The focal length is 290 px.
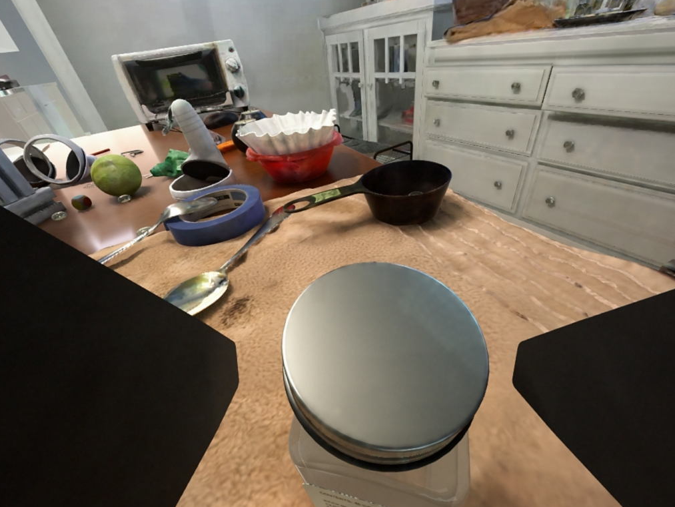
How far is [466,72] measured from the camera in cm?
139.3

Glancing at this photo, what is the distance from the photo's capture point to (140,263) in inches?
11.32

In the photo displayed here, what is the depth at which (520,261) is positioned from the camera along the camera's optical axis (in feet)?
0.746

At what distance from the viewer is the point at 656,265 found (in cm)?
111.2

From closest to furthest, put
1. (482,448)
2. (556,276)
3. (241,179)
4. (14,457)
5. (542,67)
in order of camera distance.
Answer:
1. (14,457)
2. (482,448)
3. (556,276)
4. (241,179)
5. (542,67)

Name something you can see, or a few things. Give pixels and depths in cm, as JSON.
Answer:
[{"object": "drawer", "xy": [652, 84], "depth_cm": 87.7}, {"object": "white coffee filters", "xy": [274, 139], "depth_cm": 36.2}, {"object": "jar lid", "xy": [354, 363], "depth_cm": 5.5}, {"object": "cupboard door", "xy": [418, 34], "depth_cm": 158.4}]

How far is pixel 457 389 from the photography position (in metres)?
0.052

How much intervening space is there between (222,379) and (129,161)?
1.733 feet

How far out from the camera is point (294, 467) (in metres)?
0.134

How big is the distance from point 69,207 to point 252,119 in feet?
1.131

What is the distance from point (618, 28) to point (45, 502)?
1.516 m

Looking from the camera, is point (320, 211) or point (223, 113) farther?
point (223, 113)

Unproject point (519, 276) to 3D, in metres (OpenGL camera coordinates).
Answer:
(0.134, -0.017, -0.215)

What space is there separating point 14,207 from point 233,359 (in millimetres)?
543

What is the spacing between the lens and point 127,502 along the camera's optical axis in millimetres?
34

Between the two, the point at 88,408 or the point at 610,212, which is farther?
the point at 610,212

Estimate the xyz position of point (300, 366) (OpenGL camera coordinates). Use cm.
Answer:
(-0.7, -2.1, -5.5)

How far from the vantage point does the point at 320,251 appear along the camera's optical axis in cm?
27.3
